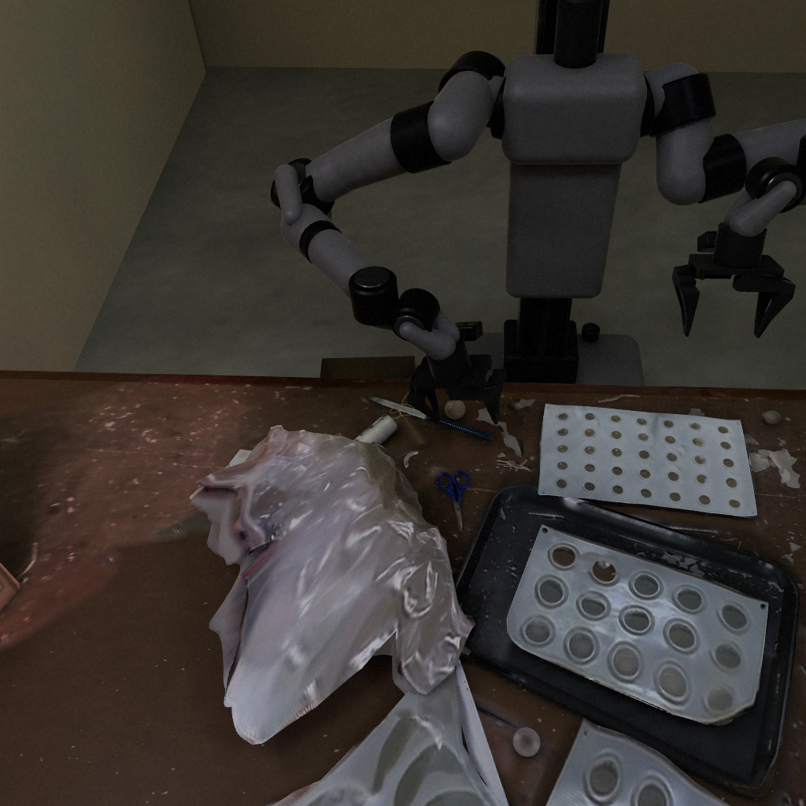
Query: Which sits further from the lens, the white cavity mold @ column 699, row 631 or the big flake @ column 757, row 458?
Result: The big flake is further.
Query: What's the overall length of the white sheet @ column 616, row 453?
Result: 32 centimetres.
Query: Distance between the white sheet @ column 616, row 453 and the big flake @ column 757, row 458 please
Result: Best guess: 22 centimetres.
